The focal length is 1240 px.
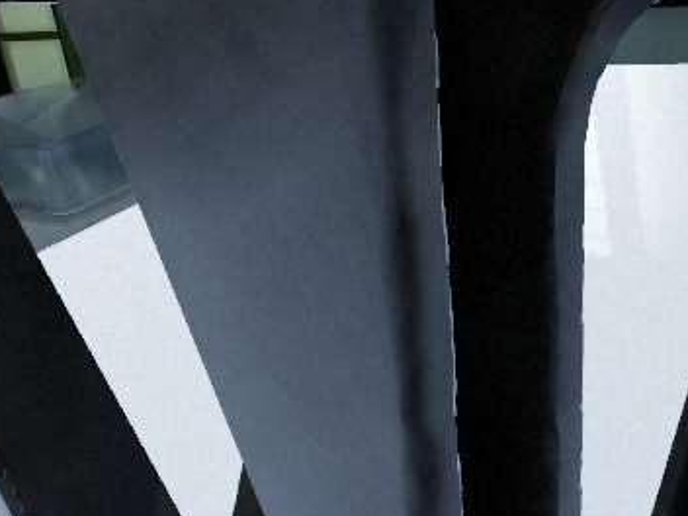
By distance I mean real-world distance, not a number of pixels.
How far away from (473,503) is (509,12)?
0.072 ft

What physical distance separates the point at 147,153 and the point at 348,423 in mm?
11

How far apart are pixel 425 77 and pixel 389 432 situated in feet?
0.043

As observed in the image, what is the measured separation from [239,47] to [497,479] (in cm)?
2.2

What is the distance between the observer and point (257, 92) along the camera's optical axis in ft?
0.115

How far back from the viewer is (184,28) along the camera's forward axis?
3.6cm

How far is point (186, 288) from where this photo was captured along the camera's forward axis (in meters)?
0.045

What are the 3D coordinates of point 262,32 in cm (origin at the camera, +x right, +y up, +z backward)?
(-0.2, 0.6, -3.3)

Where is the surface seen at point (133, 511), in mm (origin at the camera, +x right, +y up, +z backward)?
(-14, -17, -86)

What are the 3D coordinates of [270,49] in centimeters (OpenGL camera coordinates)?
(-0.2, 0.6, -3.3)

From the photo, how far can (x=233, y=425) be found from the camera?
0.049 metres

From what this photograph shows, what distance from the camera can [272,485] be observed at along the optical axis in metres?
0.049

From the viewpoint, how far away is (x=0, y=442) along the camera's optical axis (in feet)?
0.263

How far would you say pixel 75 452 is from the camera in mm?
83

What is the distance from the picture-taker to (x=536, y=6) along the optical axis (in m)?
0.036

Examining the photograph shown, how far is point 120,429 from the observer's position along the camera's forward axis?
0.085m
